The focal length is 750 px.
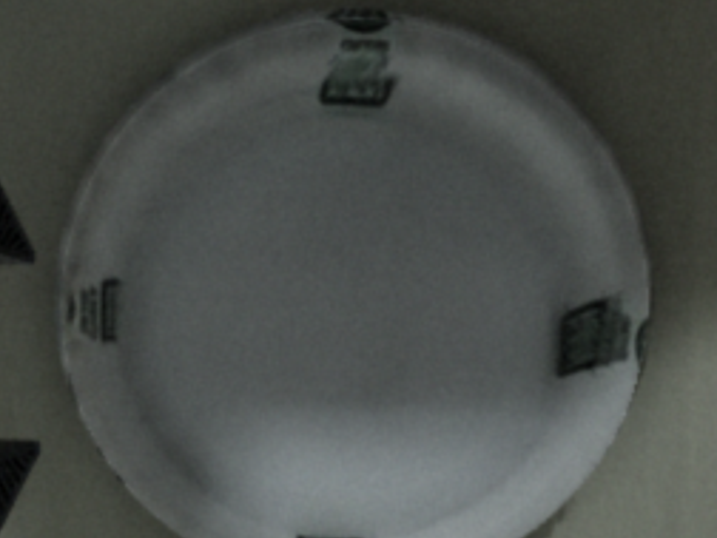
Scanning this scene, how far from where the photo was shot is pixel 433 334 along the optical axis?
0.867ft

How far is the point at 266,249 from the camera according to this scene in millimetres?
257

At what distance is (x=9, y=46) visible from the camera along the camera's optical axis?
0.279 meters

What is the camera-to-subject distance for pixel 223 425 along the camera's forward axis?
0.868 feet

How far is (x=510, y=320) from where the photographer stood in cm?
26.5

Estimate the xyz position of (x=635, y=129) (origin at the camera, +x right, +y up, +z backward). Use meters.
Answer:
(0.096, 0.049, -0.297)

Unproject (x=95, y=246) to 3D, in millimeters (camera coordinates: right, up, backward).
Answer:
(-90, 7, -244)

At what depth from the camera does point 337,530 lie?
271 mm

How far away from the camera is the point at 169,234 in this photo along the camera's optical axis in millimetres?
255

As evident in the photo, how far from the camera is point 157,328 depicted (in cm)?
25.9

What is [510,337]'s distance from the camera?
0.266 metres

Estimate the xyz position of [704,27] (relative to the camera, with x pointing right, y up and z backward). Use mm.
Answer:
(116, 83, -294)

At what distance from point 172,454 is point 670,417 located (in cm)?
19.2
